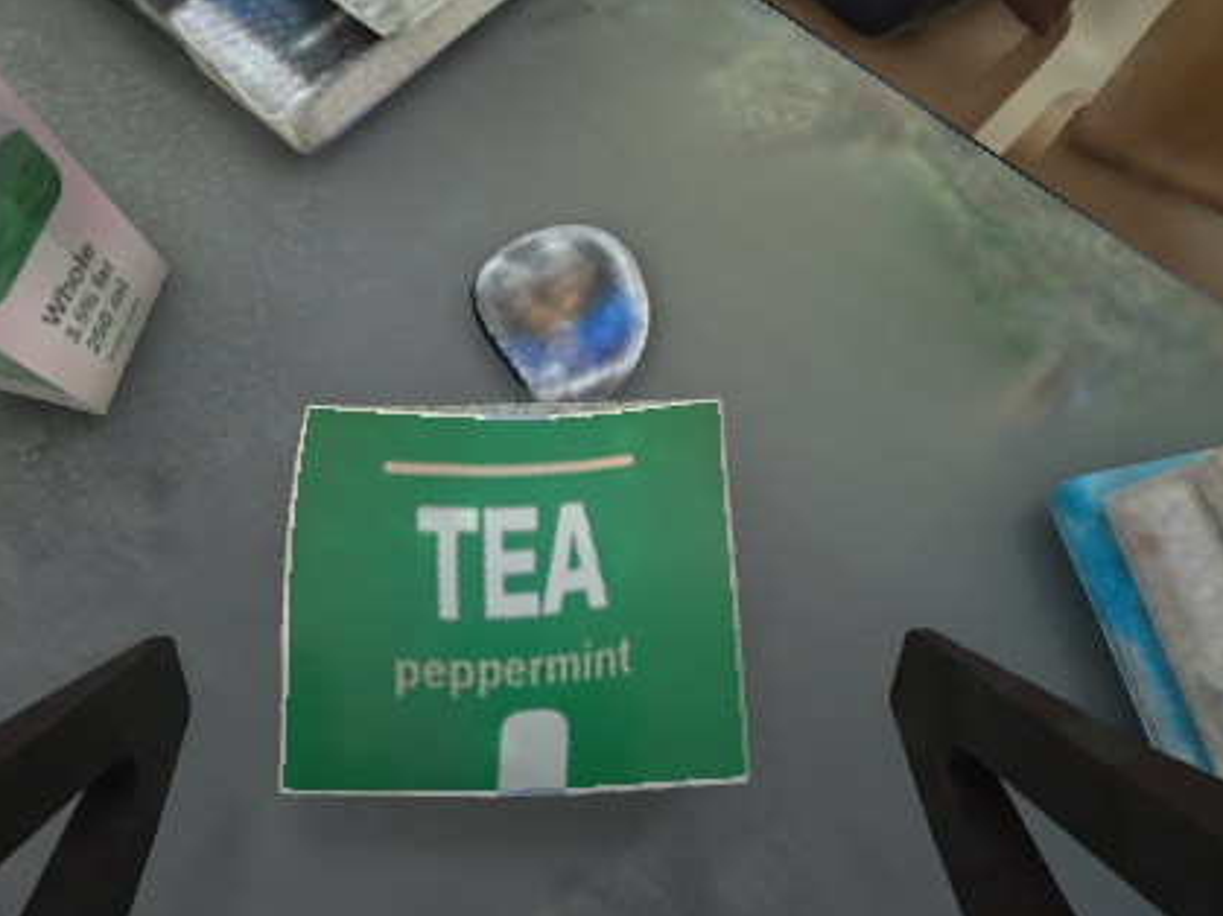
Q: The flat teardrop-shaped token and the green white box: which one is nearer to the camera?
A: green white box
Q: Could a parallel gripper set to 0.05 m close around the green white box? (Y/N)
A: N
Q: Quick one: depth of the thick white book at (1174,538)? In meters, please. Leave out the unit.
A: 0.174
